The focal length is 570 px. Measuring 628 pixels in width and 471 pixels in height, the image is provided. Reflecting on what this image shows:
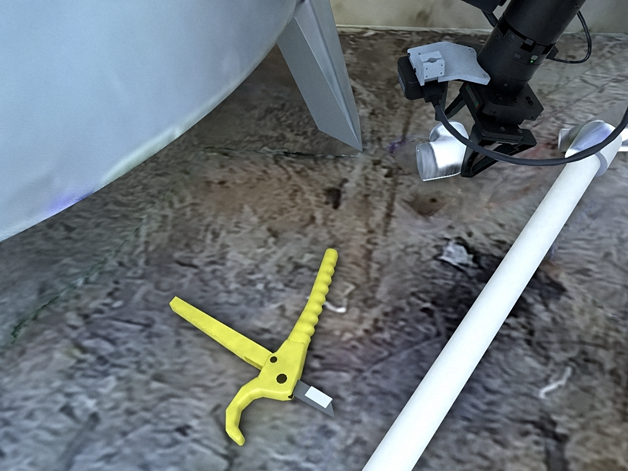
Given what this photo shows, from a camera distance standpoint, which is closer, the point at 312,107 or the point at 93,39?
the point at 93,39

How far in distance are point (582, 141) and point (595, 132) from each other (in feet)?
0.057

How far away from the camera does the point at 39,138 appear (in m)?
0.354

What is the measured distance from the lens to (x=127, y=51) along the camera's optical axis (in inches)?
14.45

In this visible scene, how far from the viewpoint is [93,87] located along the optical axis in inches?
14.21

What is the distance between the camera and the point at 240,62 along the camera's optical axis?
0.460 m

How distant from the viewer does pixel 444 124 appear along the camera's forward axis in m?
0.520

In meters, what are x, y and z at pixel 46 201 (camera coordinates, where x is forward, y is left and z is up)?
(0.379, 0.180, 0.023)

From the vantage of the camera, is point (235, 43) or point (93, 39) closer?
point (93, 39)

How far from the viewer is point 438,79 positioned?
536mm

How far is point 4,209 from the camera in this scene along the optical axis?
0.366 meters

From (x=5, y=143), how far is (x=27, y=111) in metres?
0.024

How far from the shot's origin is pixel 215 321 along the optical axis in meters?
0.542

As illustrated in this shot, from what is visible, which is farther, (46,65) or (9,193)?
(9,193)

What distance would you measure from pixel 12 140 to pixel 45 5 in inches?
3.26

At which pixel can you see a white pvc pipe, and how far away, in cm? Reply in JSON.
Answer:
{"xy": [452, 368], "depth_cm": 45.0}

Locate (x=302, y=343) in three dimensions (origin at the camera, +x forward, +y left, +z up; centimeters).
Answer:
(51.1, 1.0, -9.7)

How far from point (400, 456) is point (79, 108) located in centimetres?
32.6

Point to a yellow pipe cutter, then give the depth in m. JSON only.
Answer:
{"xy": [274, 375], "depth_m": 0.492}
